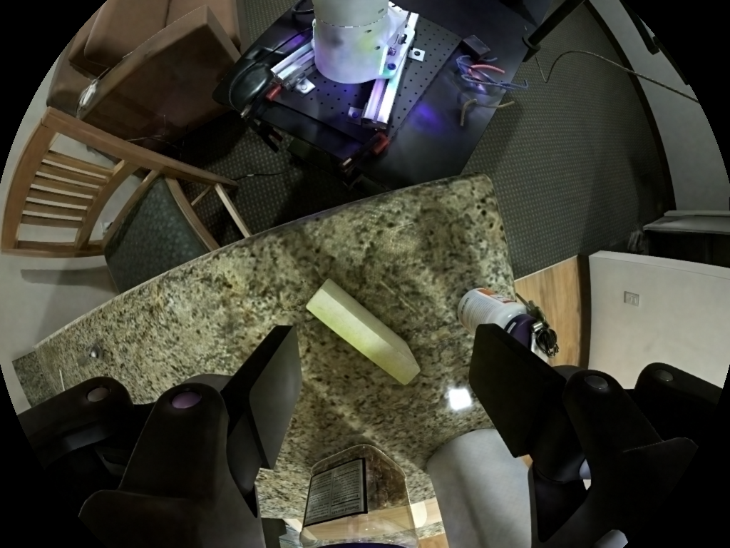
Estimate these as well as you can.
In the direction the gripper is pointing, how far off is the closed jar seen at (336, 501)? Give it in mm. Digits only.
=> 94
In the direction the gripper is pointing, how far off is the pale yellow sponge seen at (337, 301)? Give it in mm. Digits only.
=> 125
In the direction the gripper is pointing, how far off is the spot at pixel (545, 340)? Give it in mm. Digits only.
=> 75
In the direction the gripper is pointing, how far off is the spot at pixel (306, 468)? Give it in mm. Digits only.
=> 183
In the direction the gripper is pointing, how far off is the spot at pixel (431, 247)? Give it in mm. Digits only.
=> 195
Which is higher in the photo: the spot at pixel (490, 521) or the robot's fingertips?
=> the robot's fingertips
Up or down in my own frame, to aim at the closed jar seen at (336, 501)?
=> down
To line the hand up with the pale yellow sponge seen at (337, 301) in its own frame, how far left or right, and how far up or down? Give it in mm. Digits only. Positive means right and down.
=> -29, 18
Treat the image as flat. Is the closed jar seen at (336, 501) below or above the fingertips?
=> below
